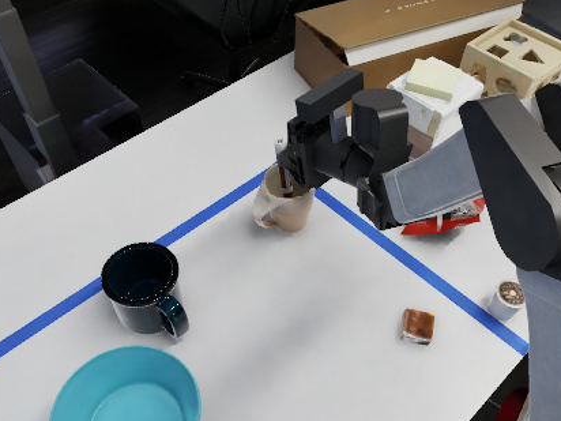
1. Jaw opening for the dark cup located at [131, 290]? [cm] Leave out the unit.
9.5
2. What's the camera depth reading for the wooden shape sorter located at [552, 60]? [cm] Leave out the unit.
95.2
